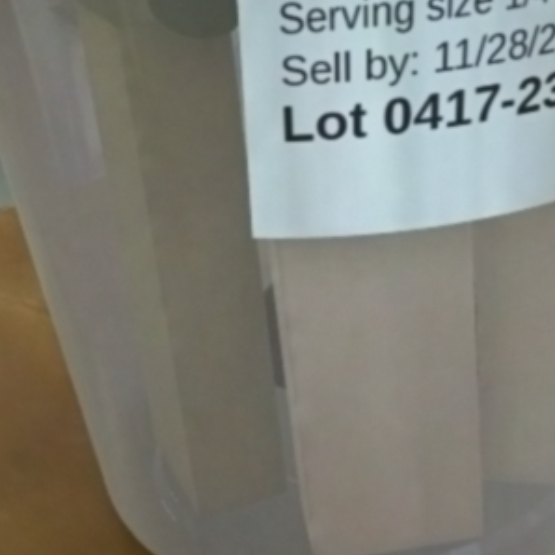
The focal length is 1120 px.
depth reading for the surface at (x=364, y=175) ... 0.114m.
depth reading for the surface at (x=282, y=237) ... 0.119m.
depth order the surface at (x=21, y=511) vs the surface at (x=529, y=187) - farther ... The surface at (x=21, y=511).
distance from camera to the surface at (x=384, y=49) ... 0.108m.
